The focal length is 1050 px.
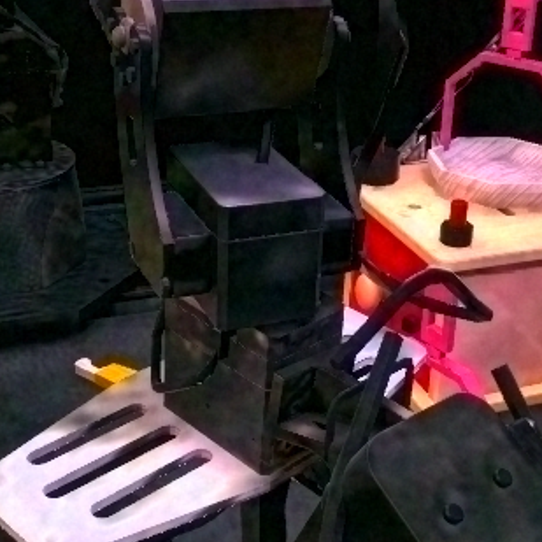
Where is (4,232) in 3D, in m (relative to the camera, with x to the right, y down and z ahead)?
(-0.173, -0.025, 0.693)

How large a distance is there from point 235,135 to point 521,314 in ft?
1.318

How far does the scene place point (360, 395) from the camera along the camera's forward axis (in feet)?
0.883

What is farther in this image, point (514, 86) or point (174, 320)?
point (514, 86)

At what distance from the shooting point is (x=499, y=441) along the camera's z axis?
26.4 cm

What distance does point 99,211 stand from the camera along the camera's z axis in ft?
2.991

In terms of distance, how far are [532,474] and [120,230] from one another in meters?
0.588

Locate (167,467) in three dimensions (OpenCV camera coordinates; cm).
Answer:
(-2.9, 5.5, 29.5)

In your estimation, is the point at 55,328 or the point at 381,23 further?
the point at 55,328

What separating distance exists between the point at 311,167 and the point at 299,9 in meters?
0.052

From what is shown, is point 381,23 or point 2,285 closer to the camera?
point 381,23

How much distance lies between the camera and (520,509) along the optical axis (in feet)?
0.829

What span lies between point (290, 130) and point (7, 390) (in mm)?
410

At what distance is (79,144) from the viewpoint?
3.036ft

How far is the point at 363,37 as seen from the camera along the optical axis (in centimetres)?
94.8

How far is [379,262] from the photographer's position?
2.220ft

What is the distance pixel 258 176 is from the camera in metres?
0.271

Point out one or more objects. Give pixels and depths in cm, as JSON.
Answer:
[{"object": "octagonal container", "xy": [470, 179], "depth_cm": 64.5}]
